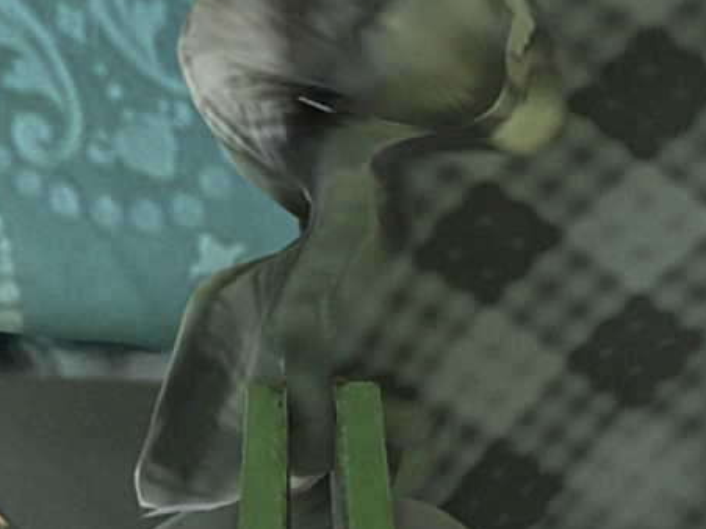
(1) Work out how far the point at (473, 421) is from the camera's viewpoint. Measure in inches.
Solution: 6
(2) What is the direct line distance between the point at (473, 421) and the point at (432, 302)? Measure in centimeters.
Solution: 3
